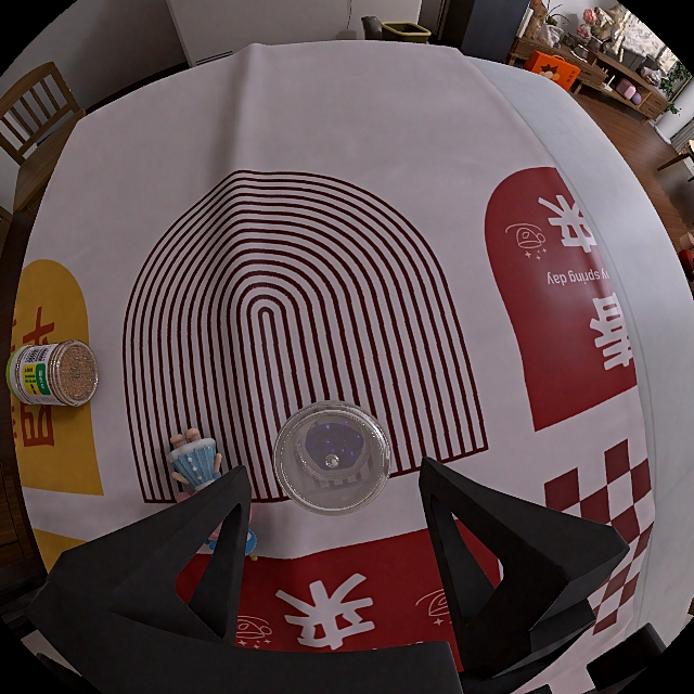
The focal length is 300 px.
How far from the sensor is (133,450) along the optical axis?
15.0 centimetres

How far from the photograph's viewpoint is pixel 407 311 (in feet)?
0.566

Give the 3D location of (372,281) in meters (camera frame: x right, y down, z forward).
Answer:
(0.015, -0.039, 0.176)

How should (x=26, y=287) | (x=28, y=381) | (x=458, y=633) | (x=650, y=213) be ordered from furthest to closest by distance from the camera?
(x=650, y=213), (x=26, y=287), (x=28, y=381), (x=458, y=633)

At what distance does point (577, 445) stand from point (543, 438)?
33 mm

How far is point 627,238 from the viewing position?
200 mm

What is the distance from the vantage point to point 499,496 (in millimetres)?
63

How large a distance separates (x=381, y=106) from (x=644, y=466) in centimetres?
38.8

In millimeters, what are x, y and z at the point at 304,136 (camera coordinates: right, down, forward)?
(-34, -169, 201)

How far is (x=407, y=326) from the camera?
0.560ft

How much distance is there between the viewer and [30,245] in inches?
7.06

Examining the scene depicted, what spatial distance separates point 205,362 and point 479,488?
152 mm

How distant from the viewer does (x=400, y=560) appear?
0.469 ft

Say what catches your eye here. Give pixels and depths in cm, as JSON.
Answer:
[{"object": "toothpick jar", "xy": [42, 375], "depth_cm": 11.5}, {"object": "clear jar", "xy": [330, 465], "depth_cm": 9.5}]

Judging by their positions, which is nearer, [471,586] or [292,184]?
[471,586]

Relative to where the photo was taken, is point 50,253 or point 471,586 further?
point 50,253

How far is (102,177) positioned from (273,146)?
18.3cm

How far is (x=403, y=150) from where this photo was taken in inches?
7.87
